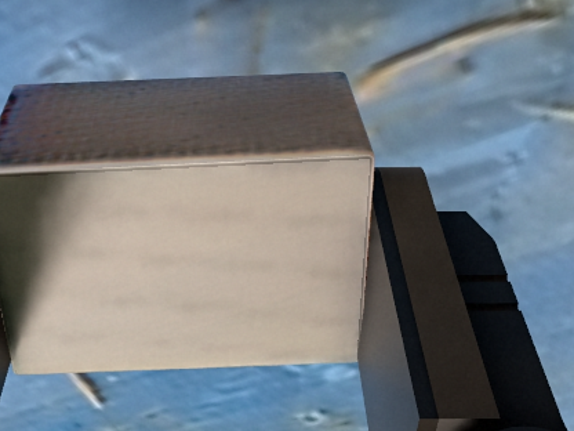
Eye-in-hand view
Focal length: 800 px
Estimate depth: the small block @ (111, 195). -> approximately 3.2 in
How far away from the viewer does the spot at pixel (391, 188) sit? -> approximately 3.5 in
Find the distance between the spot at pixel (82, 322) and the camera. -> approximately 3.7 in
